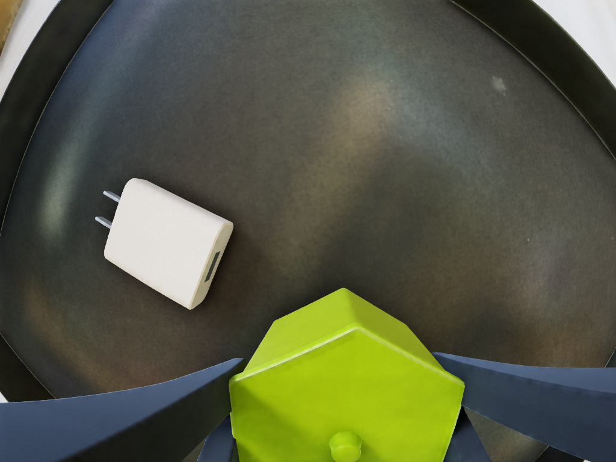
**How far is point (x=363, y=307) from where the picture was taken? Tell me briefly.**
Point (x=363, y=307) lies at roughly 7.9 cm from the camera.

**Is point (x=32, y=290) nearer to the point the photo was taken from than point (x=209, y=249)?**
nope

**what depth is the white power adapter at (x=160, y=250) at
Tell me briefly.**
The z-distance from the camera to the white power adapter at (x=160, y=250) is 10.0 cm.

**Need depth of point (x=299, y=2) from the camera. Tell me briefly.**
The range from the camera to point (x=299, y=2) is 11.0 cm.

